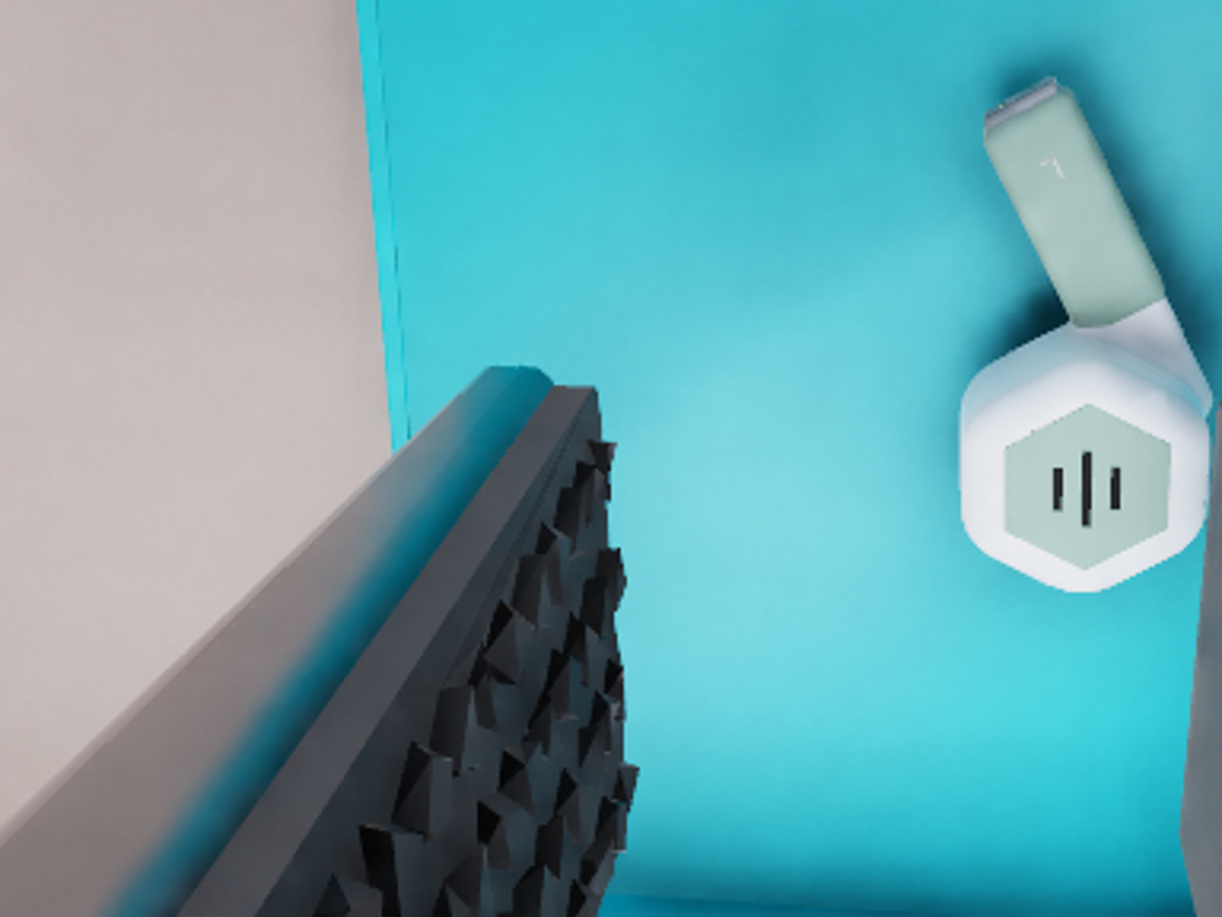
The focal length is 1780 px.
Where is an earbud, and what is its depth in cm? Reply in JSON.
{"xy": [1102, 488], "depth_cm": 11.8}
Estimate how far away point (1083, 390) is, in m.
0.12
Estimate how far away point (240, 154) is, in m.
0.12
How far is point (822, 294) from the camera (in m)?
0.13
